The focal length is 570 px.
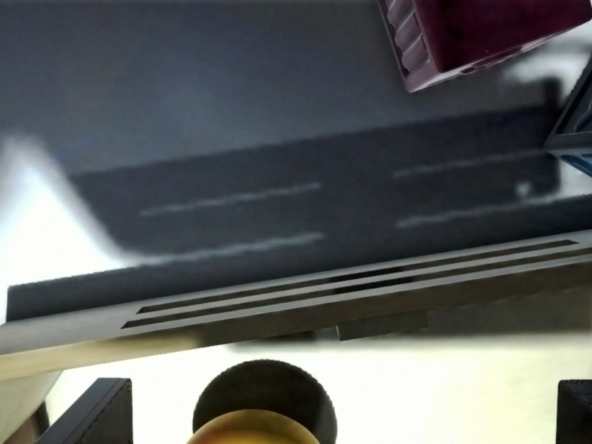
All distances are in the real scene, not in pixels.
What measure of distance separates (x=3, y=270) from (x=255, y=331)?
4.74 inches

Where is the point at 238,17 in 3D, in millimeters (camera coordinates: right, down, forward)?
(-23, -82, 231)

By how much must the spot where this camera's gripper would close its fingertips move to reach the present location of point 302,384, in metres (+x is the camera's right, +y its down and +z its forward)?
(-0.007, 0.028, 0.111)

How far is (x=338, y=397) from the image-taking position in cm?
24.0

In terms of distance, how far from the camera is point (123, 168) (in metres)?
0.236

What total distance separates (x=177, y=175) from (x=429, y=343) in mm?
126

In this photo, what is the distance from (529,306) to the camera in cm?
23.7

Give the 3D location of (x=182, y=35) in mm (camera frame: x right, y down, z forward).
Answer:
(-46, -75, 231)

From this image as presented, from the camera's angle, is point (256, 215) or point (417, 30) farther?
point (256, 215)

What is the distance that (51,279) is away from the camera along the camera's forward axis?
241mm

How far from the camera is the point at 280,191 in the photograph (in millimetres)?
238

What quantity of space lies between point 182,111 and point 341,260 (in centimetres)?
9.0

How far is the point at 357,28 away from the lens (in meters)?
0.232

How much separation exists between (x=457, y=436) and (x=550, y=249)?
9.0 centimetres

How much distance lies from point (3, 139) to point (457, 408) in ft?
0.717

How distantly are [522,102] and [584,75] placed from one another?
2.7 cm

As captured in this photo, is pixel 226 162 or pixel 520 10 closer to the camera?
pixel 520 10

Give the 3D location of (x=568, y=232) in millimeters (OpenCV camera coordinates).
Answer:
(115, 5, 240)

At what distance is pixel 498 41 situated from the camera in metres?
0.181

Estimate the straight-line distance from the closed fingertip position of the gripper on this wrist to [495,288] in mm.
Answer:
84

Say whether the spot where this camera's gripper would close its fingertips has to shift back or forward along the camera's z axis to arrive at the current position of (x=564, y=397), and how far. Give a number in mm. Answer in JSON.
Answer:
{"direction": "back", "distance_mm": 18}

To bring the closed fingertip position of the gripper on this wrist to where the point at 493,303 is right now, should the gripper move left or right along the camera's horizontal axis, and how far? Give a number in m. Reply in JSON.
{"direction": "right", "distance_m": 0.072}

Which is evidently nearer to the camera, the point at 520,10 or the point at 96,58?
the point at 520,10

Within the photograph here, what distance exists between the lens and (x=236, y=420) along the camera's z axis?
205 millimetres

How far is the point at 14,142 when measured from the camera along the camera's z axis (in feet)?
0.771
